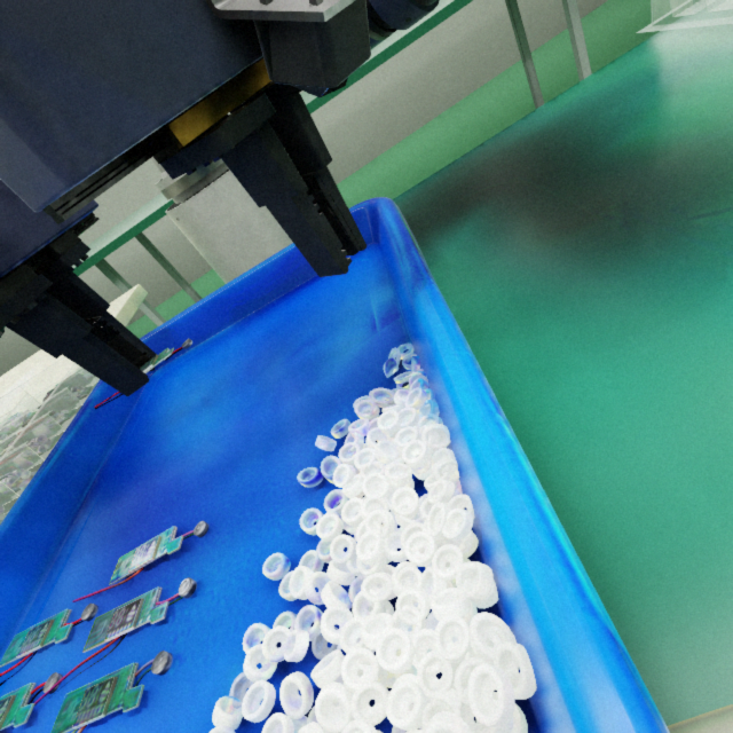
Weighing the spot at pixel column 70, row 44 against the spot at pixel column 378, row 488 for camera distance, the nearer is the spot at pixel column 70, row 44.
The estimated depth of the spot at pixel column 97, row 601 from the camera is 178 millimeters.
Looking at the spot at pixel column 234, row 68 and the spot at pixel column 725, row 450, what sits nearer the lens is the spot at pixel column 725, row 450.
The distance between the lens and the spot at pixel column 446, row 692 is 85 millimeters.
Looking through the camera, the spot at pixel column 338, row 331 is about 239 millimeters away.
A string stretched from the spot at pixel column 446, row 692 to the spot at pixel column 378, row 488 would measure 57 millimeters.
